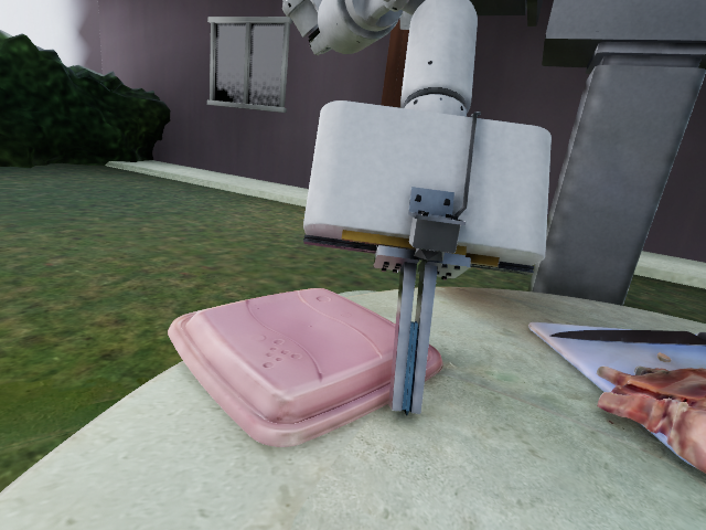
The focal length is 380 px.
Q: How distant is the pink plastic lid seen at (324, 339) from the spot at (174, 271), in cm?
A: About 185.4cm, straight-line.
Q: What's the range from the camera to the pink plastic lid seen at (324, 339), in cm?
A: Maybe 28.0cm.
Q: how far apart the spot at (371, 380) and the kitchen knife seen at (640, 335)
Report lengths in cm.
A: They're about 31.2cm apart.
